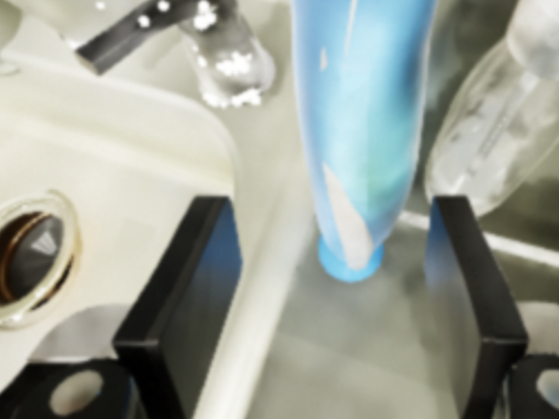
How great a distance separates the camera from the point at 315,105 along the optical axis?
0.157 ft

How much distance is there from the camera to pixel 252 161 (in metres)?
0.222

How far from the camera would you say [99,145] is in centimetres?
40.8

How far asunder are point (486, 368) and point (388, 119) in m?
0.038

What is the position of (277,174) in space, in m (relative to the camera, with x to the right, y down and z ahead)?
(0.002, -0.019, 0.217)

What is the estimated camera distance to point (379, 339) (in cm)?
19.1

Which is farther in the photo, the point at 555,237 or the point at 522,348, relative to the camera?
the point at 555,237

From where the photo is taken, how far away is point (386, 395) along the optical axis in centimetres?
18.6

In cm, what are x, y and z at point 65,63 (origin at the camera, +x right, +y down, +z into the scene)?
(-12.5, -9.0, 27.2)

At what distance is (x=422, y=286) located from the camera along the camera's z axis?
190 mm

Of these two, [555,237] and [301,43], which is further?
[555,237]

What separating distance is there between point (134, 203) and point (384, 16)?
379mm

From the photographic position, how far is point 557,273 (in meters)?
0.174

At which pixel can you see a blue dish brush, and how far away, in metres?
(375, 5), 0.032 metres

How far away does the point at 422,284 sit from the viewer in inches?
7.50

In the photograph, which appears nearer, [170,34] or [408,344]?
[408,344]

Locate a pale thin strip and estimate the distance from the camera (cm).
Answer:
[524, 248], 17.4 cm

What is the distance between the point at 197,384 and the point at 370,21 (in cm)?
6.3

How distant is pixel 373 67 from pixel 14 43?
31.5 cm

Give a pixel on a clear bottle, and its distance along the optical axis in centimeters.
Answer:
(533, 90), 8.3 centimeters
